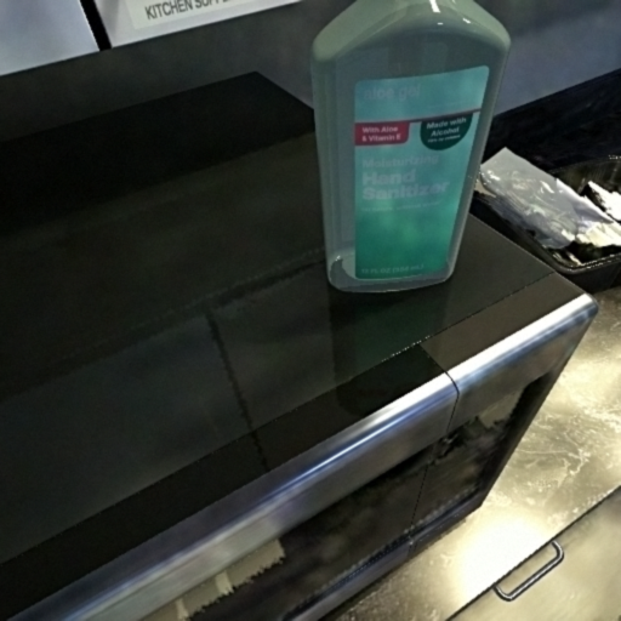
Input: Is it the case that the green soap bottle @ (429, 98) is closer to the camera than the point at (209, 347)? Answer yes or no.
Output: yes
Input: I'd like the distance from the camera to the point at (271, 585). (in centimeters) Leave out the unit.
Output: 27.6
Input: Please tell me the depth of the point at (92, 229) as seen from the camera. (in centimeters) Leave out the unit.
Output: 31.7
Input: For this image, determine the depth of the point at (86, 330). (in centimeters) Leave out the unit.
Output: 24.8
